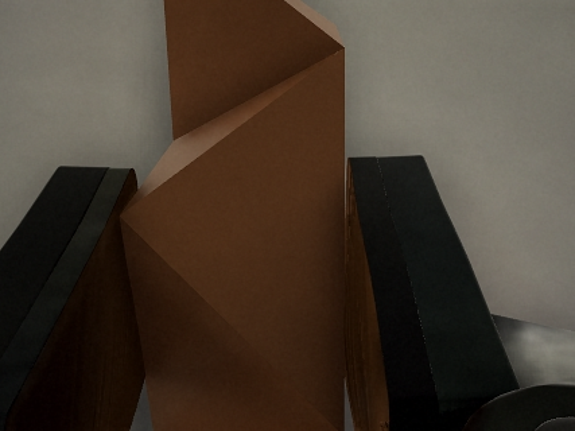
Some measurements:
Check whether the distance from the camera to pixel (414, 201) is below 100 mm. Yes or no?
Yes.
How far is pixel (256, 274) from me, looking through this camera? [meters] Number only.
0.067
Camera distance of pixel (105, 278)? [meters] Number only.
0.063
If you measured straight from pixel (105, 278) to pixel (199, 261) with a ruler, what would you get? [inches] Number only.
0.3
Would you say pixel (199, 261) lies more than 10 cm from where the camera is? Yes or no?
No.
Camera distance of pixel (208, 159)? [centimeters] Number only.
6.9
